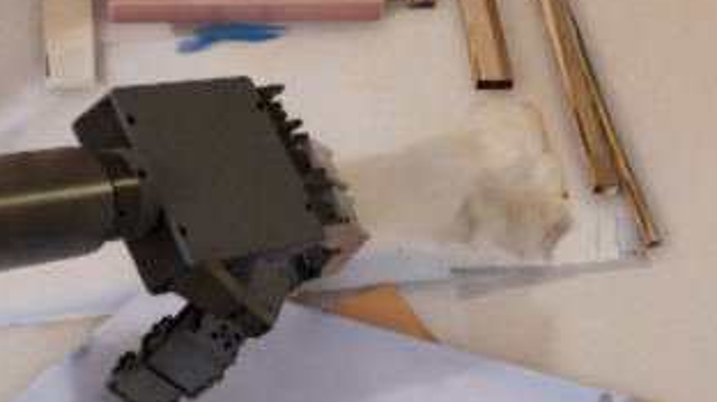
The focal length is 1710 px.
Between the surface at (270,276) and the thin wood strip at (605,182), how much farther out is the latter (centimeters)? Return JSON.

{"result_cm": 26.5}

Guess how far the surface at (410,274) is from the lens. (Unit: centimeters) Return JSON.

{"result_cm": 103.0}

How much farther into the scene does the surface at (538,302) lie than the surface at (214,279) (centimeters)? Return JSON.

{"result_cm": 25.3}

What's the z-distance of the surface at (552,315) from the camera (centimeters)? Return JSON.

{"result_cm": 103.1}

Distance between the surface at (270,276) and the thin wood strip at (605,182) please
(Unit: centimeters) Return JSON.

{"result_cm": 33.4}

